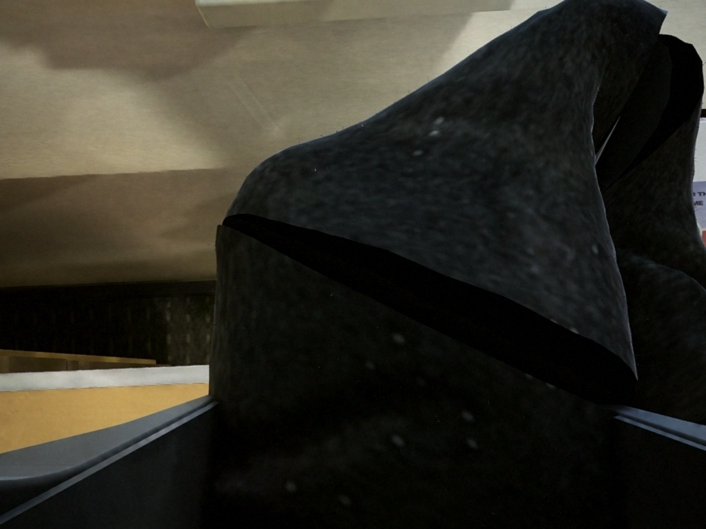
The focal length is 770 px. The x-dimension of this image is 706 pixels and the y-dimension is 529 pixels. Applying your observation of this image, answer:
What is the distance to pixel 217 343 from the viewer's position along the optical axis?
115mm

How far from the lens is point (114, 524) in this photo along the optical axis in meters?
0.067

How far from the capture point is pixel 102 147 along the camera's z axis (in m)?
0.408

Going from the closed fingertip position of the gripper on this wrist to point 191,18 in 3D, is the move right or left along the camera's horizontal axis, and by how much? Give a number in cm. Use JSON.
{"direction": "left", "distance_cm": 6.3}

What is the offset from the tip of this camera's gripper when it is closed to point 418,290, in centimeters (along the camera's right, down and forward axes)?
(0.6, -2.0, 1.2)

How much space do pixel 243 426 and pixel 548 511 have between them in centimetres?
4.0

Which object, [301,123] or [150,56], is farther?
[301,123]

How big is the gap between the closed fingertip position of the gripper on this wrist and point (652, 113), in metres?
0.077

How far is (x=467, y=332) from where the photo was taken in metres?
0.107

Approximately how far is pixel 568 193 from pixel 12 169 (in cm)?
40.1

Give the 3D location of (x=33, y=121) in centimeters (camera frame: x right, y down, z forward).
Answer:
(-15.3, -6.8, 36.6)

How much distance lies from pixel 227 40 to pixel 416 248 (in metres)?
0.207

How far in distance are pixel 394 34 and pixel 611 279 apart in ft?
0.672

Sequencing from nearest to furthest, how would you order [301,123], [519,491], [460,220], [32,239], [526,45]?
[519,491]
[460,220]
[526,45]
[301,123]
[32,239]

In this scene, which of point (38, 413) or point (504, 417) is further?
point (38, 413)

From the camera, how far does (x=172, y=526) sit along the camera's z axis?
0.086 m

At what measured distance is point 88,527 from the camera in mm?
61

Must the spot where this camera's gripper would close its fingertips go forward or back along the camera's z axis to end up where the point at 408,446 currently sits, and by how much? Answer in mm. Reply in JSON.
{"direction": "back", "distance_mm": 31}

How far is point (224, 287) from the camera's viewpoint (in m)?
0.115

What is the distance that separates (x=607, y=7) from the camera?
5.51 inches

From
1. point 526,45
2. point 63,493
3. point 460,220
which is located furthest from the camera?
point 526,45

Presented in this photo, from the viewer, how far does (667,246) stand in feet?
0.454

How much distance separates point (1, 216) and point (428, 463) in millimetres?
538

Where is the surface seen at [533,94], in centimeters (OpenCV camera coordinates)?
(3.1, -2.9, 13.0)

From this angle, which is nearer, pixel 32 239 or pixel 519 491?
pixel 519 491

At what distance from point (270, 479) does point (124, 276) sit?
2.650 feet

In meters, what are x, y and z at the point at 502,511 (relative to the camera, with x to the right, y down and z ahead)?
(0.018, 0.029, 0.091)
